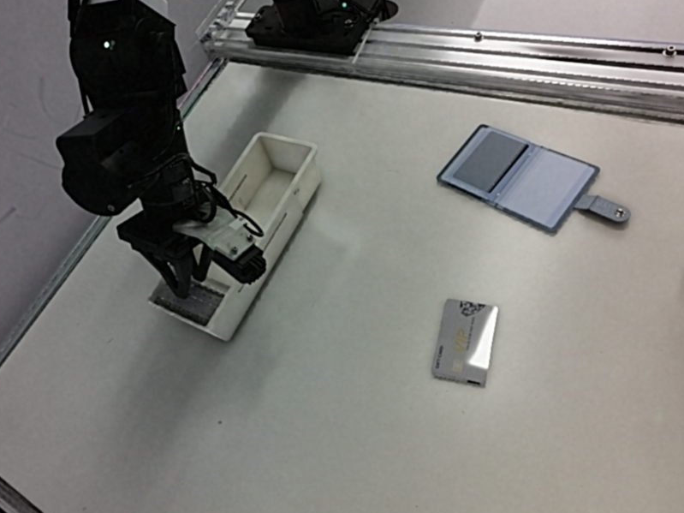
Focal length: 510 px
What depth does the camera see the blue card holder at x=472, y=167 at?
roughly 64.3 cm
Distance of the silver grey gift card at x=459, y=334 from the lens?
roughly 54.8 cm
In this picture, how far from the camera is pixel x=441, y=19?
roughly 80.4 cm
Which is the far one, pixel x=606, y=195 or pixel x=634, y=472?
pixel x=606, y=195
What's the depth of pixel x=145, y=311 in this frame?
roughly 66.4 cm
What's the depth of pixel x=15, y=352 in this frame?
roughly 67.9 cm
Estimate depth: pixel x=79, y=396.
roughly 62.2 cm
